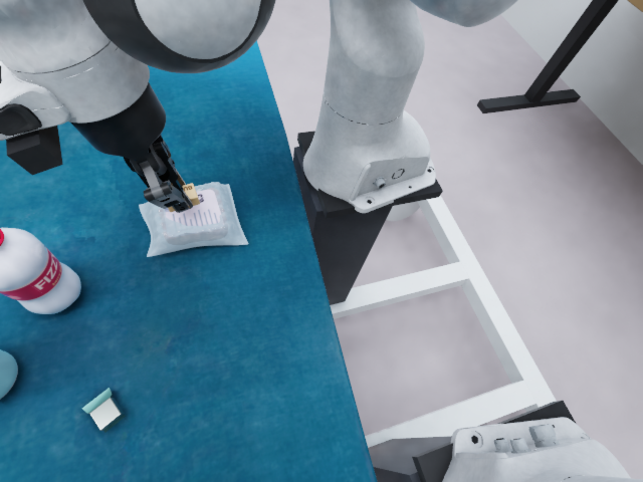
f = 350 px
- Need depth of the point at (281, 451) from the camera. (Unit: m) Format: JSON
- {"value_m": 0.381}
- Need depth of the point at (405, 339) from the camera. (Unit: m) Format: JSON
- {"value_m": 1.201}
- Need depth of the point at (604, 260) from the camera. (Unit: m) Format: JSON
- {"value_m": 1.475}
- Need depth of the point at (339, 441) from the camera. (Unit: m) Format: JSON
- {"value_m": 0.392}
